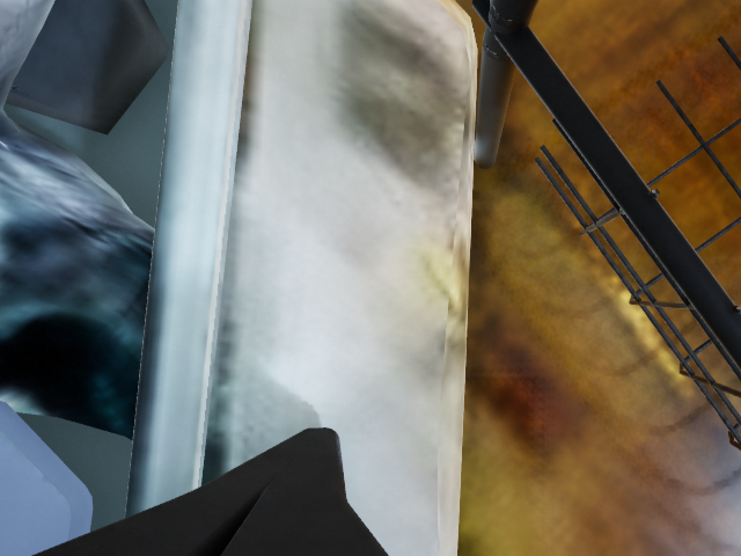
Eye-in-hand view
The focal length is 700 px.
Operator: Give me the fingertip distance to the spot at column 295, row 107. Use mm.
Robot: 54 mm
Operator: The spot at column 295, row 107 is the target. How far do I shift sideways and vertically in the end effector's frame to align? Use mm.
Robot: 5 mm to the left, 49 mm up
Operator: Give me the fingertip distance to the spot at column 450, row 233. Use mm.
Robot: 40 mm
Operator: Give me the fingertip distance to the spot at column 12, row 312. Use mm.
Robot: 51 mm
